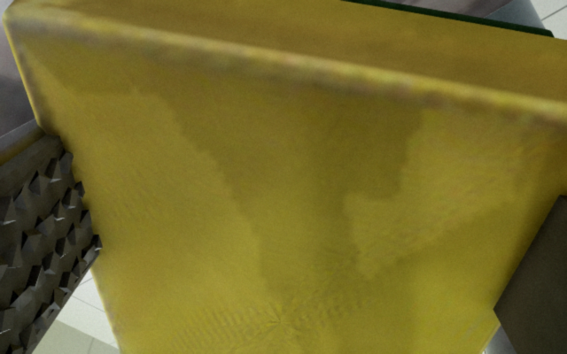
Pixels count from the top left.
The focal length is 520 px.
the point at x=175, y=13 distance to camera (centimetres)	6.3
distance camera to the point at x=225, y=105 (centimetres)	6.3
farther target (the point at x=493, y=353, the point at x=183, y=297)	point at x=493, y=353
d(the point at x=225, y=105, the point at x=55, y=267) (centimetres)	3.3
